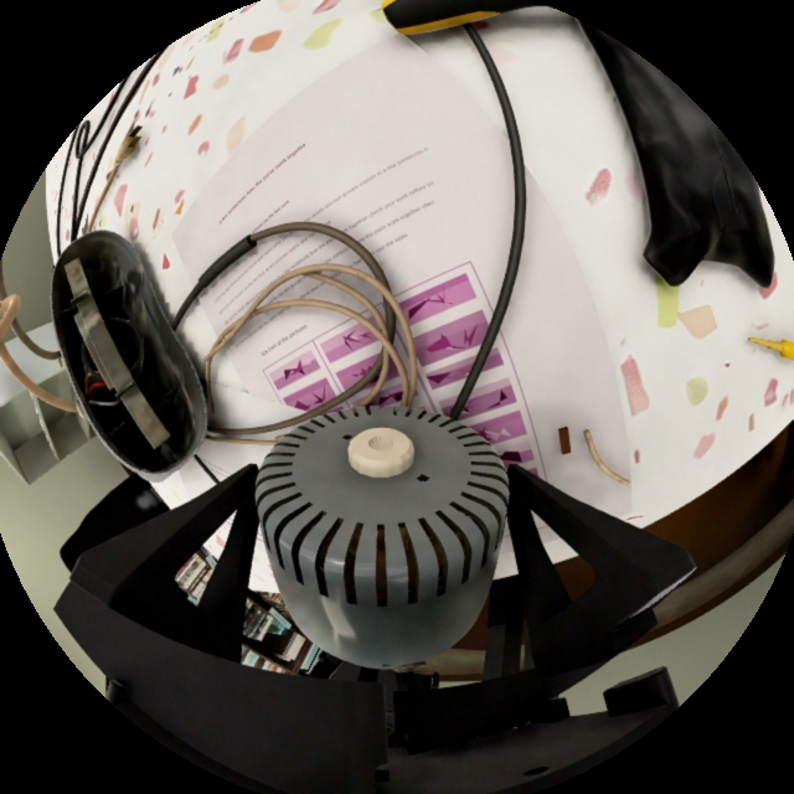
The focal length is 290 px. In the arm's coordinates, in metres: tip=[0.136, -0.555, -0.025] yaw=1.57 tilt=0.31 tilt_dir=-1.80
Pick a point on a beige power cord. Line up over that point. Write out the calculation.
Beige power cord: pixel (408, 331)
Spot straight below the gripper: (387, 471)
Error right in the picture ~ 0.000 m
Error up in the picture ~ 0.049 m
Picture right, in the arm's axes = (cos(yaw), sin(yaw)) = (cos(1.57), sin(1.57)) = (0.001, 1.000)
Picture up, in the arm's axes = (-sin(yaw), cos(yaw)) = (-1.000, 0.001)
Move = error right * picture right + error up * picture up = 0.000 * (0.001, 1.000) + 0.049 * (-1.000, 0.001) = (-0.049, 0.000) m
New position = tip + move = (0.136, -0.555) + (-0.049, 0.000) = (0.087, -0.555) m
Distance to move = sqrt((-0.049)**2 + 0.000**2) = 0.049 m
Already lined up (within 0.02 m)? 0.049 >= 0.02, so no
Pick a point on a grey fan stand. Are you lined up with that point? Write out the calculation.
Grey fan stand: pixel (124, 336)
Spot straight below the gripper: (387, 471)
Error right in the picture ~ -0.232 m
Error up in the picture ~ 0.045 m
Picture right, in the arm's axes = (cos(yaw), sin(yaw)) = (cos(1.57), sin(1.57)) = (0.001, 1.000)
Picture up, in the arm's axes = (-sin(yaw), cos(yaw)) = (-1.000, 0.001)
Move = error right * picture right + error up * picture up = -0.232 * (0.001, 1.000) + 0.045 * (-1.000, 0.001) = (-0.045, -0.232) m
New position = tip + move = (0.136, -0.555) + (-0.045, -0.232) = (0.091, -0.787) m
Distance to move = sqrt((-0.045)**2 + (-0.232)**2) = 0.236 m
Lined up (within 0.02 m)? 0.236 >= 0.02, so no
